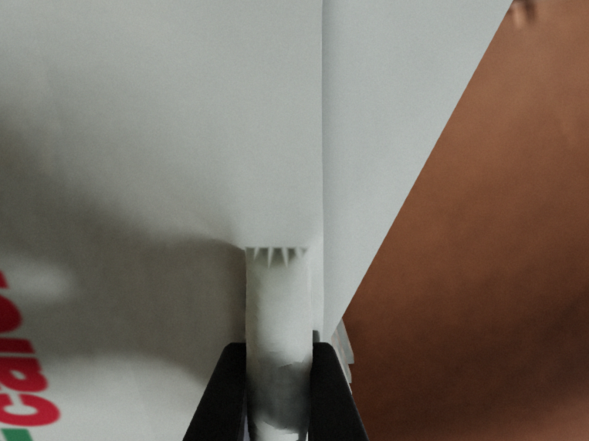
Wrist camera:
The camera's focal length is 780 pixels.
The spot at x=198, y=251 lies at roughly 109 mm from the camera.
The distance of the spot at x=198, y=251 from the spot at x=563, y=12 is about 97 mm.
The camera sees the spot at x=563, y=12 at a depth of 159 mm.
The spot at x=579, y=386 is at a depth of 253 mm.
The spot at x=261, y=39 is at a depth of 92 mm.
